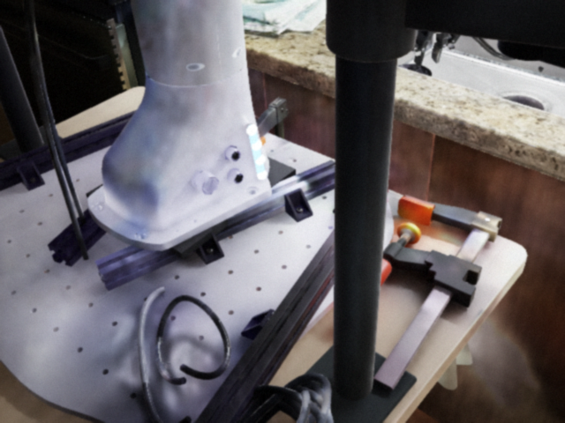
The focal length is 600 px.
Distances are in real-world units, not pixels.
The vector from pixel 152,164 to pixel 42,192 has a length of 228 mm.
The depth of pixel 42,192 minus the depth of pixel 243,267 comes out to 130 mm.
The z-distance from the camera to the clamp at 463,270 is 603 mm.
The segment joining pixel 243,267 and the clamp at 463,270 has a length of 225 mm.
The range from the camera to pixel 132,161 is 630 mm.
From where the picture was taken, pixel 169,353 is about 555 mm away.
The z-distance from the camera to pixel 259,278 is 625 mm.
The distance from the camera to pixel 278,330 comes out to 547 mm.
